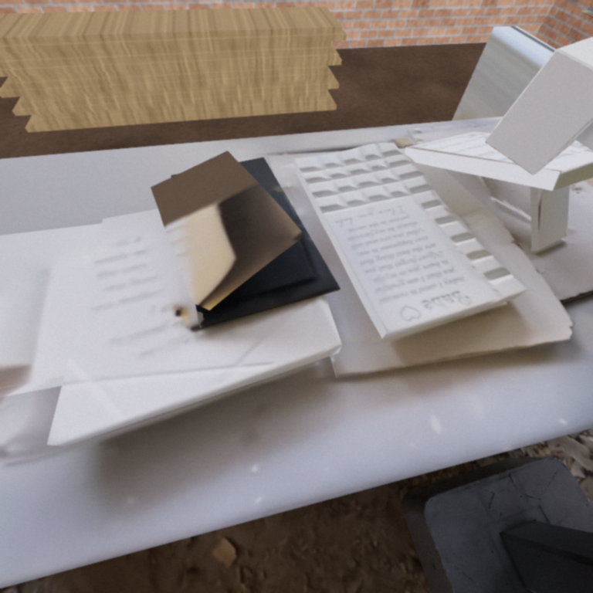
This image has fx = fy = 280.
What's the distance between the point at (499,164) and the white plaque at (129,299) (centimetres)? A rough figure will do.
Around 39 cm.

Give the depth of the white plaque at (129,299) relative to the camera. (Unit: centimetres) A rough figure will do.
Maybe 25 cm.

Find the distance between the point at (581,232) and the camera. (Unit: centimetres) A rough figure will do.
35 cm or so.

